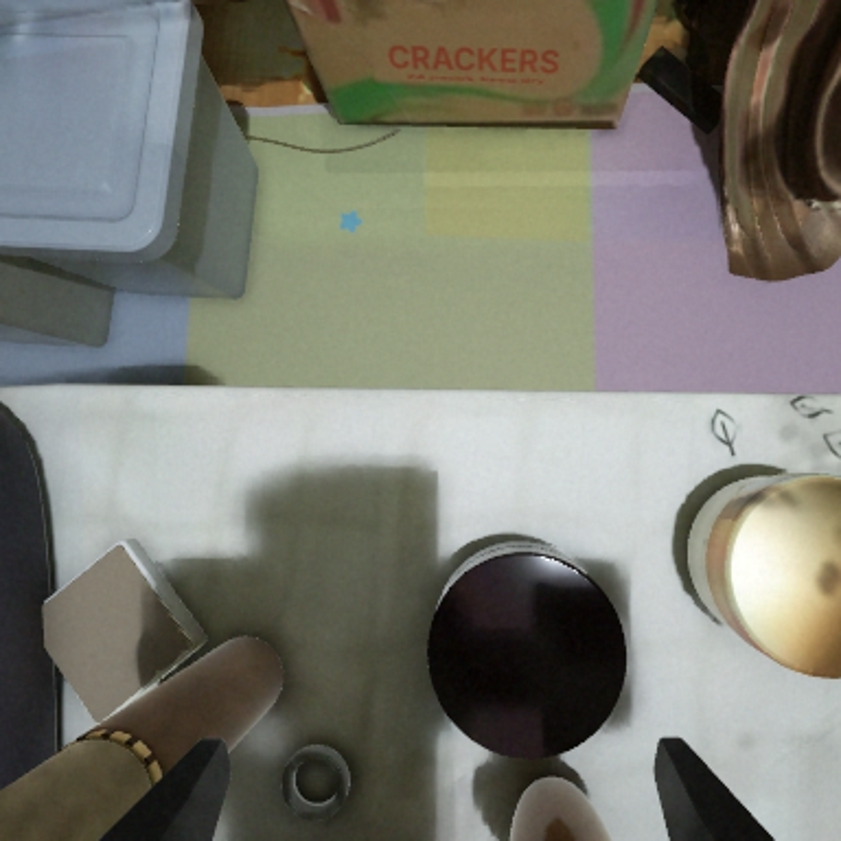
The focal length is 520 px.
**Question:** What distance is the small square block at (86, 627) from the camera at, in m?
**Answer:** Around 0.220m.

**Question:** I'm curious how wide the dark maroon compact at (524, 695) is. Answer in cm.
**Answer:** 7.2cm, roughly.

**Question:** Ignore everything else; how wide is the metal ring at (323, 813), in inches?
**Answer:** I'd put it at 1.1in.

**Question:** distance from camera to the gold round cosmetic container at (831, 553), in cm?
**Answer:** I'd say 17.9cm.

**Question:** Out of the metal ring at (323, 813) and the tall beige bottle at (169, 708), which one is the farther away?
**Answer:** Probably the metal ring.

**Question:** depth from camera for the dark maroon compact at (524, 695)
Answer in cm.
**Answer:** That's 18.7cm.

